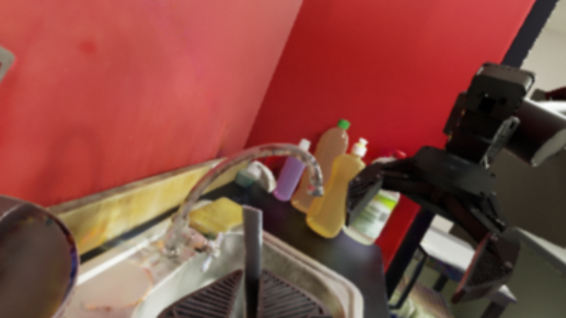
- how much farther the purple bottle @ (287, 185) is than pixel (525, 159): 399 millimetres
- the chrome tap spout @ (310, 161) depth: 375 millimetres
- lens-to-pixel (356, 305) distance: 515 millimetres
